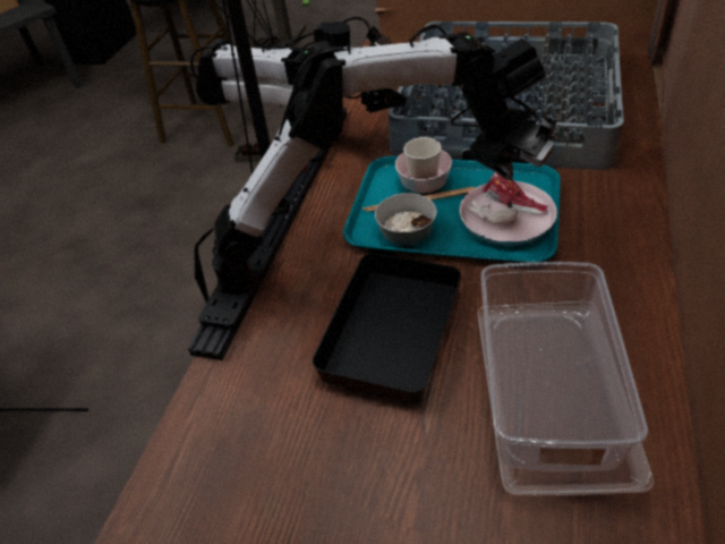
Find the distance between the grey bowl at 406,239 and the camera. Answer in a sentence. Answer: I'd say 1141 millimeters.
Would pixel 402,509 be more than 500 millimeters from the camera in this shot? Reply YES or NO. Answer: YES
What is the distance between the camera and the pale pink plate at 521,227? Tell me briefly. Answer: 1165 millimeters or so.
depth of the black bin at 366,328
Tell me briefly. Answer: Looks like 1036 millimeters.
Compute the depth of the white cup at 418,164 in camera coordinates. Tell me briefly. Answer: 1230 millimeters.
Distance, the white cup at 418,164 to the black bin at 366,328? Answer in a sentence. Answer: The distance is about 386 millimeters.
